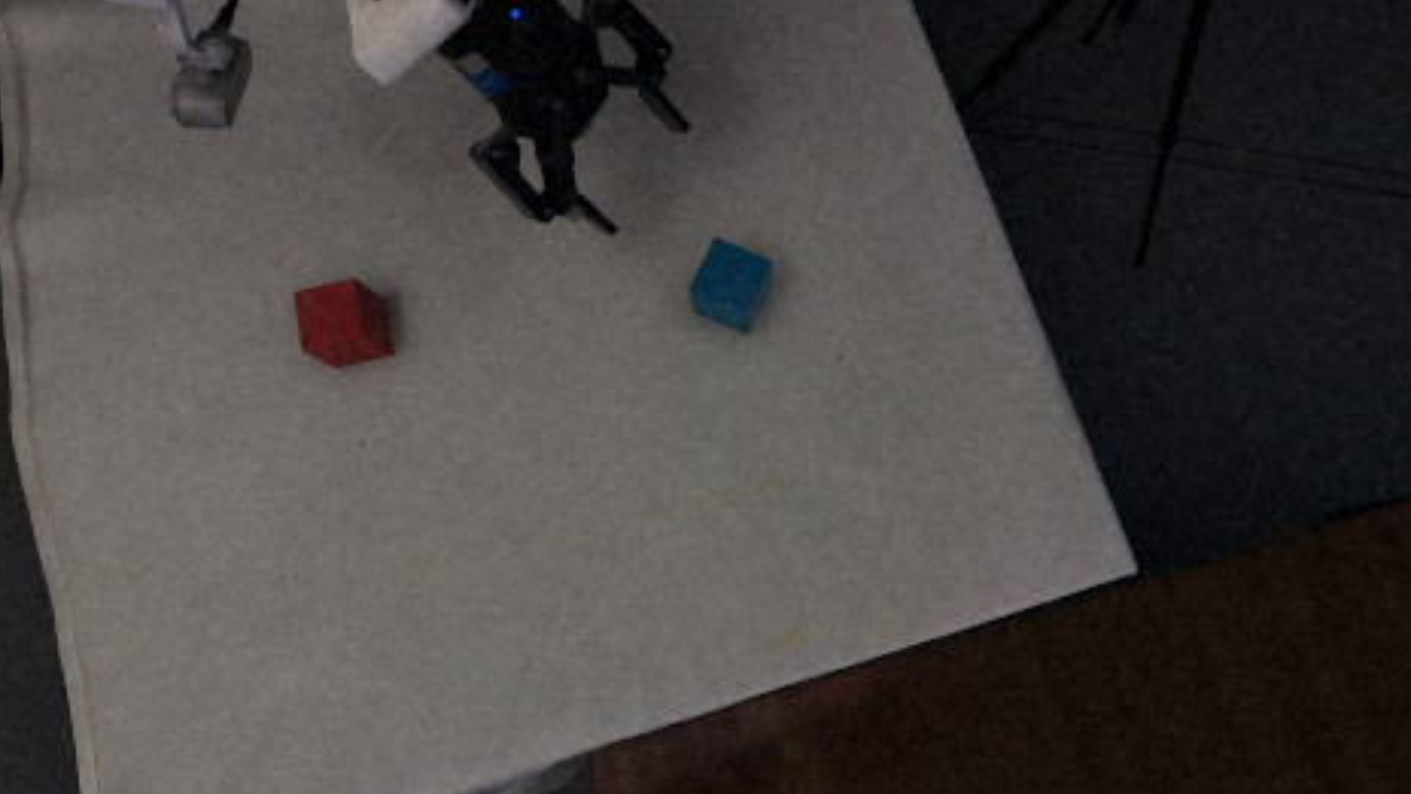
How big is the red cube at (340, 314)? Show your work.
True span: about 6.7 cm
Edge pixels: (334, 283), (352, 364)
Span in pixels = sqrt((352 - 334)^2 + (364 - 283)^2) = 83 px
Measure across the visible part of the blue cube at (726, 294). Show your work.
True span: about 6.0 cm
Edge pixels: (714, 319), (748, 252)
Span in pixels = sqrt((748 - 714)^2 + (319 - 252)^2) = 75 px
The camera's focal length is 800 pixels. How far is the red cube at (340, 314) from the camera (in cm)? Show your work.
Depth = focal length * true span / span in pixels = 800 * 6.7 / 83 = 64.6 cm
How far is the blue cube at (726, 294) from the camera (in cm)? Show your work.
Depth = focal length * true span / span in pixels = 800 * 6.0 / 75 = 64.0 cm
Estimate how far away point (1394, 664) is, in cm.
64.0
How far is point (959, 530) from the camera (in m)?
0.63
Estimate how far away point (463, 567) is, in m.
0.62
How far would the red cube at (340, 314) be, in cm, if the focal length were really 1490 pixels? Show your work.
Depth = focal length * true span / span in pixels = 1490 * 6.7 / 83 = 120.3 cm
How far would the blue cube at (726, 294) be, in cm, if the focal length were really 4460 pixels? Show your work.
Depth = focal length * true span / span in pixels = 4460 * 6.0 / 75 = 356.8 cm
